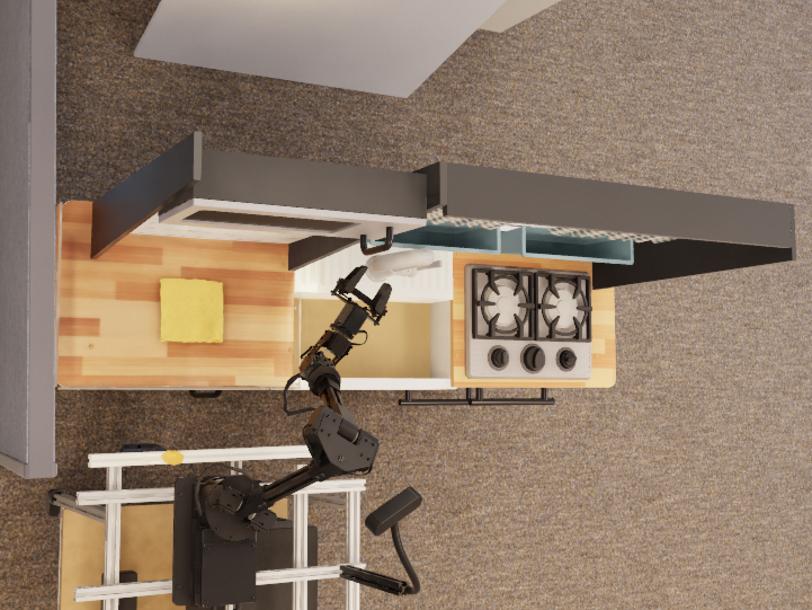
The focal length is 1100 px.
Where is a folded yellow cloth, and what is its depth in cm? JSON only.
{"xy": [189, 315], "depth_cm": 177.7}
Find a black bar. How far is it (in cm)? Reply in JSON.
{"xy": [471, 401], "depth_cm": 210.3}
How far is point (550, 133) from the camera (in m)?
2.85
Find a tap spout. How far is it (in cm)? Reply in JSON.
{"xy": [383, 261], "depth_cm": 175.5}
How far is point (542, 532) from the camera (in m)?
2.72
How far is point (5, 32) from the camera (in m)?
1.79
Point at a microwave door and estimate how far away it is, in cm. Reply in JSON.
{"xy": [368, 222], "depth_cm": 143.4}
